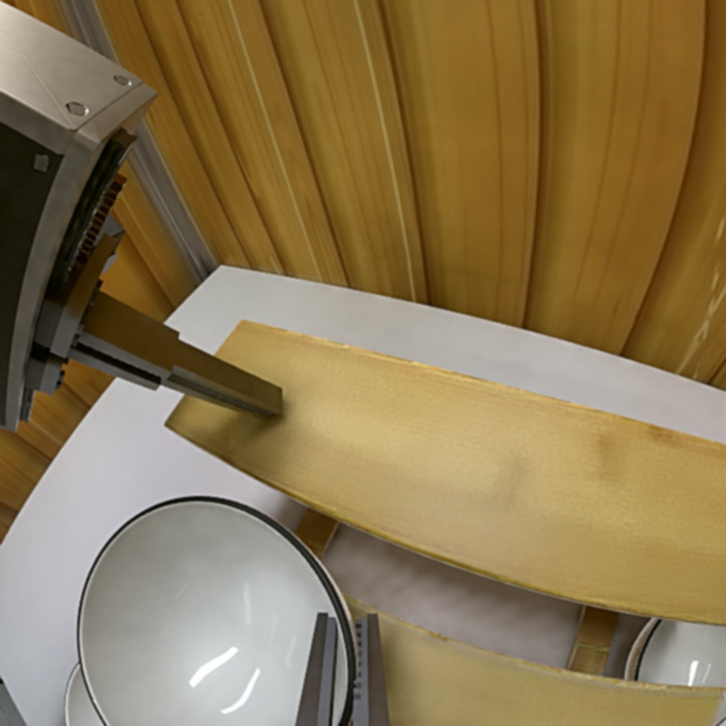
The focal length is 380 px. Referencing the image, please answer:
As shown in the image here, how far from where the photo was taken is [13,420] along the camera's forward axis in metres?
0.116

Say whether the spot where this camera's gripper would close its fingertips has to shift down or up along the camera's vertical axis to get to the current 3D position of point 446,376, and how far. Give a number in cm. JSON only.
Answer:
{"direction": "up", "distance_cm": 8.3}

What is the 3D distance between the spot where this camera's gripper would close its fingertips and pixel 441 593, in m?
0.181

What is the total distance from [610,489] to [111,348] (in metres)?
0.190

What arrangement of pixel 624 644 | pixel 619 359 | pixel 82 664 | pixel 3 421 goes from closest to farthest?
pixel 82 664
pixel 3 421
pixel 624 644
pixel 619 359

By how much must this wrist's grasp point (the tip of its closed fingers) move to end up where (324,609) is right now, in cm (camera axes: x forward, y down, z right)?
(1.7, 0.6, -1.0)

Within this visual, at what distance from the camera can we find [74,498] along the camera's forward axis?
0.364 metres

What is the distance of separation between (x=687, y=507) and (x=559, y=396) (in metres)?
0.242

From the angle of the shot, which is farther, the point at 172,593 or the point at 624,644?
the point at 624,644

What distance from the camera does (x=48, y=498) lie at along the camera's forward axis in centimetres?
37.0

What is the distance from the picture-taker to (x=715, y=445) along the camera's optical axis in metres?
0.112

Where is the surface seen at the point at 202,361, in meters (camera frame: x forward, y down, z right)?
(0.141, -0.001, -0.064)

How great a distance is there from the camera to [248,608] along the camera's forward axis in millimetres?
139

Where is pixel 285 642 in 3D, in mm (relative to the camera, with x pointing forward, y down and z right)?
(128, 120, -33)

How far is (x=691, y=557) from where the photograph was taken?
0.295 feet

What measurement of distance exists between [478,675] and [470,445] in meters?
0.107

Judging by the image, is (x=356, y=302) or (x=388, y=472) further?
(x=356, y=302)

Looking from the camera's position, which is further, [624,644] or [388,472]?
[624,644]

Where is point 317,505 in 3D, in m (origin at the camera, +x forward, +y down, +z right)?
(0.141, 0.056, -0.018)

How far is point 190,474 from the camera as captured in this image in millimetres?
361

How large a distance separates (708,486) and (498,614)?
7.54 inches

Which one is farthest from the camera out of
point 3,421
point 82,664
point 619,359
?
point 619,359

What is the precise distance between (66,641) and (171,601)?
33.4cm

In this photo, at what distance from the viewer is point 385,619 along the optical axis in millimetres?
146

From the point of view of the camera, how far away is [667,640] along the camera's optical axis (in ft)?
0.532

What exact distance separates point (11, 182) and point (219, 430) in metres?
0.144

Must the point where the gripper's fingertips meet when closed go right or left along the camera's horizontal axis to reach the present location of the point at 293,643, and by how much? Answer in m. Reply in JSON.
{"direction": "left", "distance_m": 0.024}
